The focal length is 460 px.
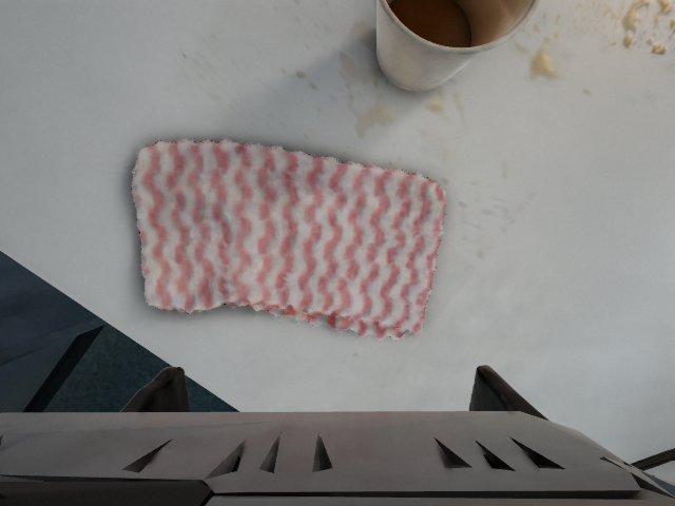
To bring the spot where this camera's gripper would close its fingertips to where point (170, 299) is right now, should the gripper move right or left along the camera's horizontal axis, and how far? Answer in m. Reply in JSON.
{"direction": "left", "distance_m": 0.098}

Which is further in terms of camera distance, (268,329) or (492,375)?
(268,329)

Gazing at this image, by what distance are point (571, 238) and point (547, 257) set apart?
0.062 feet

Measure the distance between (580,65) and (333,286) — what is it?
0.206 metres

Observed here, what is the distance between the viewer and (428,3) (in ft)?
0.860

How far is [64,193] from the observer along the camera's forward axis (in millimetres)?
285

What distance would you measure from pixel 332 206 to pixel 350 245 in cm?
2.6

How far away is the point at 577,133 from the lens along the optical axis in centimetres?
28.6

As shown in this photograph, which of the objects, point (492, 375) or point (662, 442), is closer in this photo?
point (492, 375)

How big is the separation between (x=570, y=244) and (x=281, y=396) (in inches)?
8.19

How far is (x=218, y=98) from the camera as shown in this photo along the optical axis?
0.929 ft

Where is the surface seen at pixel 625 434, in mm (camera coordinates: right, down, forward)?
(186, 118, 294)

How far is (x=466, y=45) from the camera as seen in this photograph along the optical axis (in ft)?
0.863

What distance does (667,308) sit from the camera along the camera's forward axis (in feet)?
0.955

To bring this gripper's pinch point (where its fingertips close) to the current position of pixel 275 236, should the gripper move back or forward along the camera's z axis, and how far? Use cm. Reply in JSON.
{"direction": "forward", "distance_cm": 11.7}

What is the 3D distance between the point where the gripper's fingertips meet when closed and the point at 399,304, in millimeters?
129

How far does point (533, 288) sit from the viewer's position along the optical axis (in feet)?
0.951

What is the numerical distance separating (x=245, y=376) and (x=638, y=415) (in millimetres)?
255

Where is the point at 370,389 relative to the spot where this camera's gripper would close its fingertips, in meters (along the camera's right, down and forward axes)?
(0.024, 0.040, 0.130)

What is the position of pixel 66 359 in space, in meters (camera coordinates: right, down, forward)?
(-0.573, 0.227, 0.964)

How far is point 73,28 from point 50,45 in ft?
0.058

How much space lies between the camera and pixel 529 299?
0.290m

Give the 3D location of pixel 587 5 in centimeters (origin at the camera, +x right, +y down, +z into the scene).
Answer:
(15.5, -15.3, 28.3)

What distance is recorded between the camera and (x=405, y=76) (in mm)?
257
